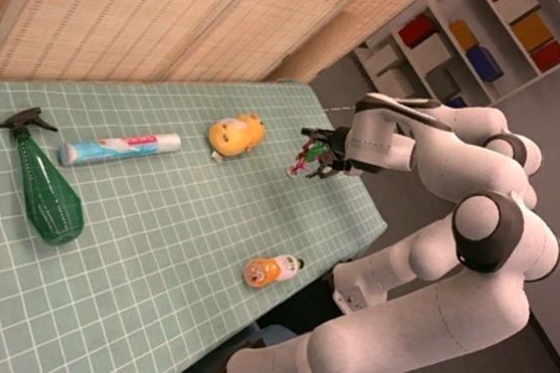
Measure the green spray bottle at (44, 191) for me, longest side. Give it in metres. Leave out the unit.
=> 0.19
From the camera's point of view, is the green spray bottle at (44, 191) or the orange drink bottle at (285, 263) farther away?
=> orange drink bottle
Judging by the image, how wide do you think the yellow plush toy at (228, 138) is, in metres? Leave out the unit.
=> 0.11
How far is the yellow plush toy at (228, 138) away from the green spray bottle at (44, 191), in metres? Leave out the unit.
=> 0.53
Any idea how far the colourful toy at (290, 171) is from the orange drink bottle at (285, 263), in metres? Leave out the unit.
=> 0.26
